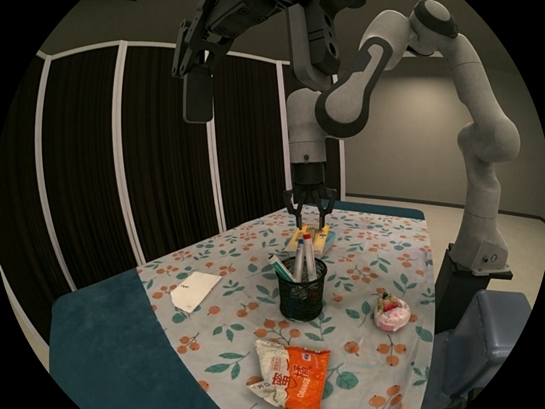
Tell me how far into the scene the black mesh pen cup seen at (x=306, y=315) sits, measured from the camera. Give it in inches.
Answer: 11.8 inches.
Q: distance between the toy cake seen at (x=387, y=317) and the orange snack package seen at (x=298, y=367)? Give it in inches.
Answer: 6.6 inches.
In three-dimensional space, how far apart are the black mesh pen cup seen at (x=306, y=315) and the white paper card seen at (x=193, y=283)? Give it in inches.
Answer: 11.3 inches.
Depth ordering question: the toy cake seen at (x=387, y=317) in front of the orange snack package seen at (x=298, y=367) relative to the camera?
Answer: No.
